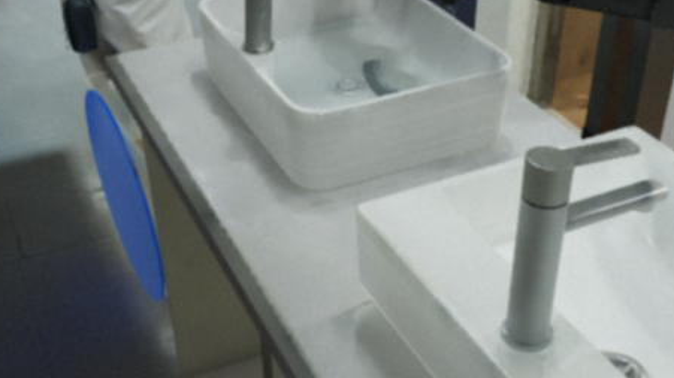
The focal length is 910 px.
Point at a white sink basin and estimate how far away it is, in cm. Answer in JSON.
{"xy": [307, 141], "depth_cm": 129.4}
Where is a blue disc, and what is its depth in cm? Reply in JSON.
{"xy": [127, 217], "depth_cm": 225.3}
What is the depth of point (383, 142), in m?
1.342
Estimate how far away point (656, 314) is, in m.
1.071
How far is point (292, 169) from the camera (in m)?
1.347
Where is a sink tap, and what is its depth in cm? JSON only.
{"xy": [544, 239], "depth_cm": 78.4}
